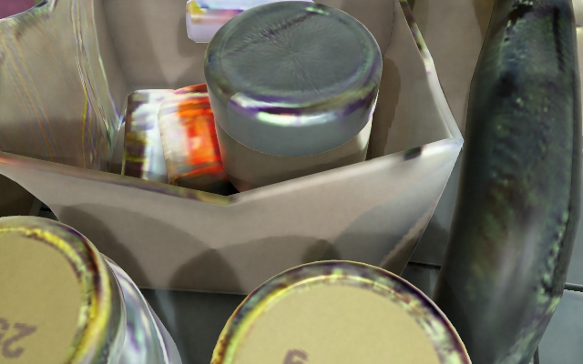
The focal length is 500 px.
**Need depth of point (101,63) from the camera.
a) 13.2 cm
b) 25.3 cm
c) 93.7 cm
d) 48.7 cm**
b

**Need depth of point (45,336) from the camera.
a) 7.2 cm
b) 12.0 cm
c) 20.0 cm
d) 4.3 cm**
b

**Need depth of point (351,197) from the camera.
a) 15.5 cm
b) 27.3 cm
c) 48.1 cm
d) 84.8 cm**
a

